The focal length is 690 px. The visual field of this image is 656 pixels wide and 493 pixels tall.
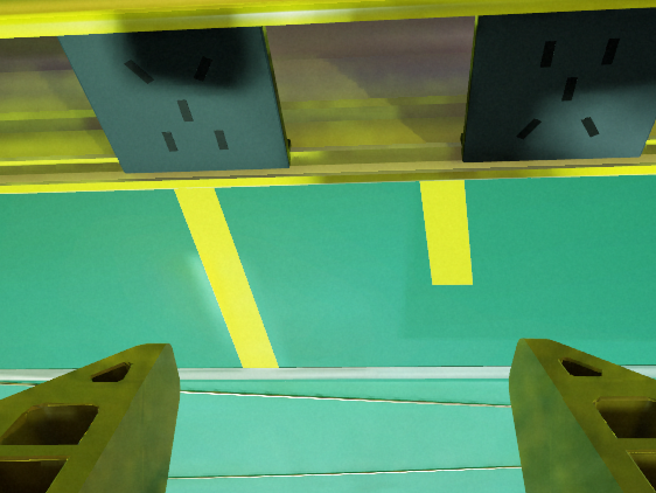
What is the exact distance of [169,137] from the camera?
0.167 metres

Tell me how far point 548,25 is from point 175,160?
9.3cm

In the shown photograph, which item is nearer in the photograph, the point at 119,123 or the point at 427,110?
the point at 119,123

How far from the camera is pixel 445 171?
17.1 centimetres

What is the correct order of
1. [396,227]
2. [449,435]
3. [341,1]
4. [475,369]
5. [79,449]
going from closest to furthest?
[79,449] < [341,1] < [396,227] < [475,369] < [449,435]

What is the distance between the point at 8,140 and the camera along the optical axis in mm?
194

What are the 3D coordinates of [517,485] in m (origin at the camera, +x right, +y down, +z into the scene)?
(0.153, 0.192, 0.561)

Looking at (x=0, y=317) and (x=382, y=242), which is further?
(x=0, y=317)

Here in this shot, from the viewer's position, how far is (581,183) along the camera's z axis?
25.0 centimetres

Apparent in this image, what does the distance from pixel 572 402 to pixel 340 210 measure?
173 millimetres

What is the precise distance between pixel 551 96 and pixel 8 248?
9.31 inches

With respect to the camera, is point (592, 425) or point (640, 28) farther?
point (640, 28)

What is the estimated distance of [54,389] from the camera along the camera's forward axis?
107 mm

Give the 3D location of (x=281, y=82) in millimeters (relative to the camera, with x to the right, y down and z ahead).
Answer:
(-13, -47, 199)

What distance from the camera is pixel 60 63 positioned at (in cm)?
20.8

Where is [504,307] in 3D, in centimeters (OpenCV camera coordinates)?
(8.3, 2.9, 32.5)

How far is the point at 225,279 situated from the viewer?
0.311 metres

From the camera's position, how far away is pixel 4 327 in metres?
0.357

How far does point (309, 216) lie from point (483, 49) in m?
0.138

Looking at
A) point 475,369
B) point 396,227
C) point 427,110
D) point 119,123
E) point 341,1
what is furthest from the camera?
point 475,369

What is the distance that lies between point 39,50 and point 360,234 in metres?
0.134

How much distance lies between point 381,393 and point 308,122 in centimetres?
25.8

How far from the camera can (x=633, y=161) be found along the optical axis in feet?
0.562
